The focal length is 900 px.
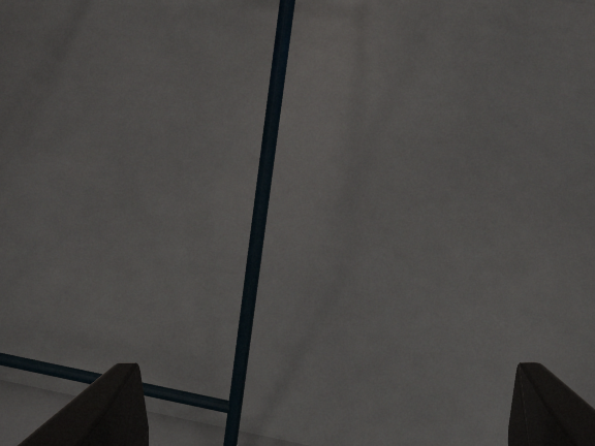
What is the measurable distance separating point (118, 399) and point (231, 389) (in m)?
0.740

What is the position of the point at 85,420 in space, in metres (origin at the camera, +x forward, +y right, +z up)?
(0.099, -0.023, -0.021)

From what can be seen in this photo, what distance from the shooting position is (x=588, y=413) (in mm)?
99

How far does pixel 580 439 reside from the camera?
0.092m

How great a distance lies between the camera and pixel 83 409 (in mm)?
102

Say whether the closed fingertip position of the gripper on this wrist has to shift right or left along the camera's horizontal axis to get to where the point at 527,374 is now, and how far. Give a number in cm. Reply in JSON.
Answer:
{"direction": "right", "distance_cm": 2.4}

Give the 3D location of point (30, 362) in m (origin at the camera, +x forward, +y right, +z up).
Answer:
(0.872, -0.255, -0.134)

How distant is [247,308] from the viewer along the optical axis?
811mm

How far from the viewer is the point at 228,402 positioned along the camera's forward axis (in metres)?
0.841

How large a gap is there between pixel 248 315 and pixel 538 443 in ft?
2.342

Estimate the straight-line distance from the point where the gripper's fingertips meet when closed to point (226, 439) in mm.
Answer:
750

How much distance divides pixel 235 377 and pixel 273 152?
0.213 m

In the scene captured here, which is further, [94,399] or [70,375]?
[70,375]

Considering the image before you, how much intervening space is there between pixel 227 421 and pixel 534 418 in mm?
760

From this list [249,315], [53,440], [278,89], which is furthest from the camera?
[249,315]

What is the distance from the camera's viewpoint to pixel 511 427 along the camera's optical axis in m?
0.121

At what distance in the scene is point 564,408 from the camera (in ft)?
0.328

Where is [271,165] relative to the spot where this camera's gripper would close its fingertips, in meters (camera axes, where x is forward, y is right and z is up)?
(0.656, -0.027, 0.073)

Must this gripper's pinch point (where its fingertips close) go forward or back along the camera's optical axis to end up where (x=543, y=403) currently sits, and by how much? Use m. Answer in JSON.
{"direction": "back", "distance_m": 0.019}

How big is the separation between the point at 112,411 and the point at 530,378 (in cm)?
5.0

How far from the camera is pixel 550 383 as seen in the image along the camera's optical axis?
108 mm

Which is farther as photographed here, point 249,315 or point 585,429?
point 249,315

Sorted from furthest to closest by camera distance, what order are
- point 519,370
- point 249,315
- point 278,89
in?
point 249,315 > point 278,89 > point 519,370

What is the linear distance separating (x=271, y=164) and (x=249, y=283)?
0.359ft

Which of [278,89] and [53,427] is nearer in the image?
[53,427]

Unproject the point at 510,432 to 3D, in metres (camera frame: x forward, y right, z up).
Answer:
(0.121, 0.029, -0.028)

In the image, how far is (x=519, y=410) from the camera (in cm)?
11.6
